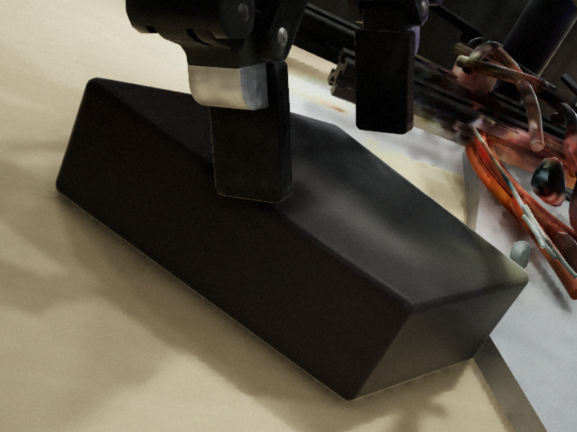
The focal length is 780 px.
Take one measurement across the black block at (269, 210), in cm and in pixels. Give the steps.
True size ≈ 15.8 cm
Edge pixels: (89, 79), (471, 358)
Apparent size = √((471 - 89)² + (358 - 79)²) = 473 px
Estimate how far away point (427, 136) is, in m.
0.461
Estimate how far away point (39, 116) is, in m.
0.291
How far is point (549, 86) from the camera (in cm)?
45.0
